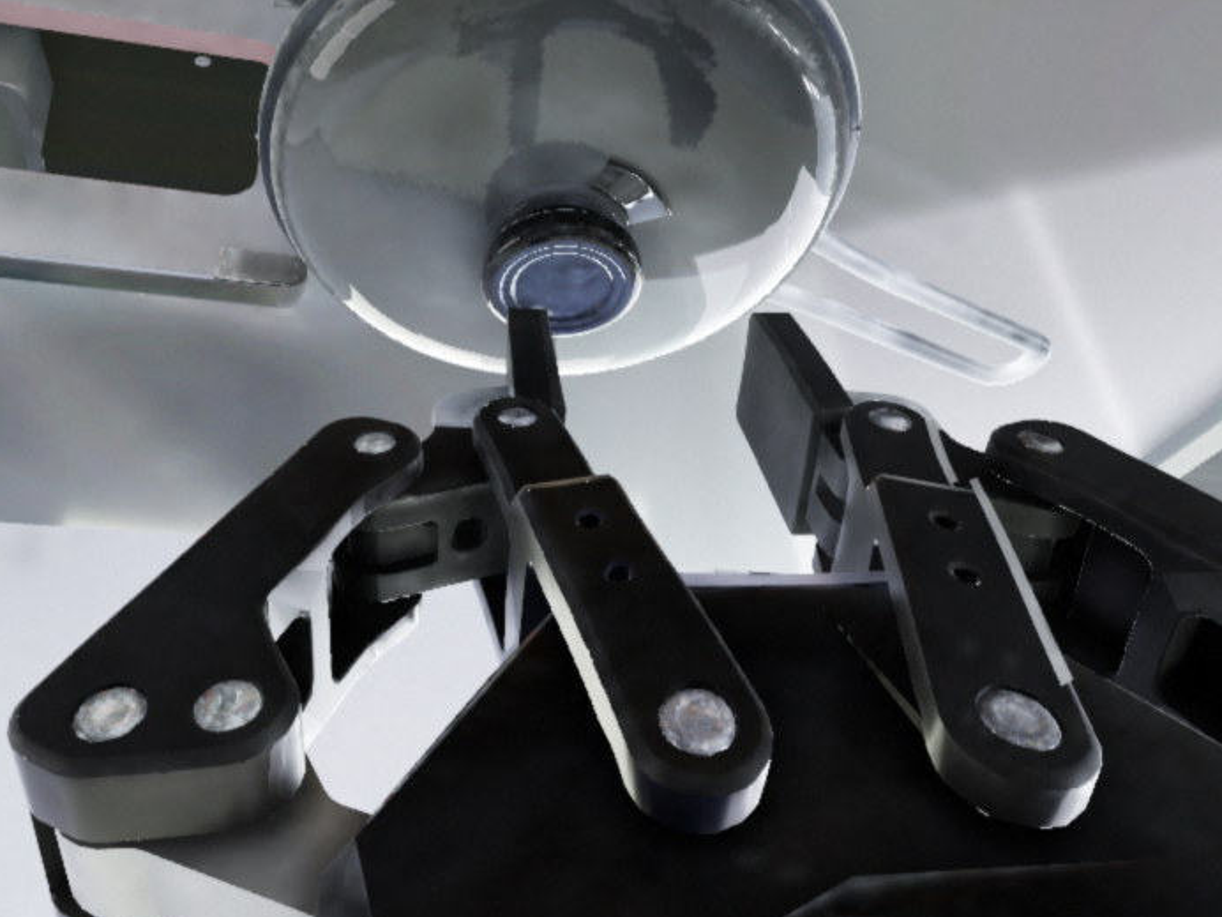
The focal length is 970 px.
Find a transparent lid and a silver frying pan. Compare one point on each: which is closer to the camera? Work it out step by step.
Transparent lid: at (664, 71), depth: about 16.5 cm
Silver frying pan: at (1009, 370), depth: about 26.2 cm
Depths: 16.5 < 26.2
Closer to the camera: transparent lid
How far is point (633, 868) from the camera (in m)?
0.069
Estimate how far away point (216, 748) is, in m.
0.075
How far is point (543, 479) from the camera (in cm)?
11.0
